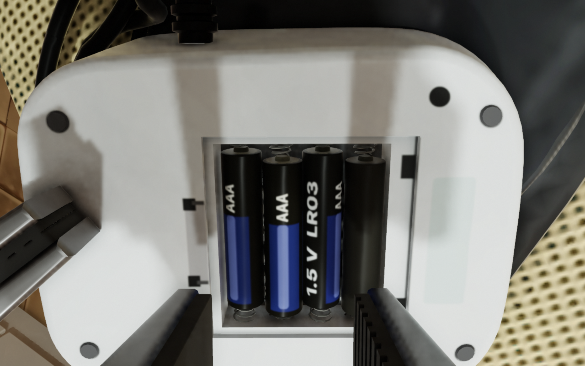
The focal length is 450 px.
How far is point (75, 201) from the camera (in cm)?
11.2
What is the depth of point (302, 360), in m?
0.124
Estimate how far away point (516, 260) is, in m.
0.134
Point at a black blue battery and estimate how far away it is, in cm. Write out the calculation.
Position in the image: (244, 173)
Endpoints: (223, 228), (263, 227)
Apparent size = √((263 − 223)² + (228 − 227)²) = 40 px
Real size ≈ 1.0 cm
Depth = focal length × real size / apparent size = 450 × 1.0 / 40 = 11.2 cm
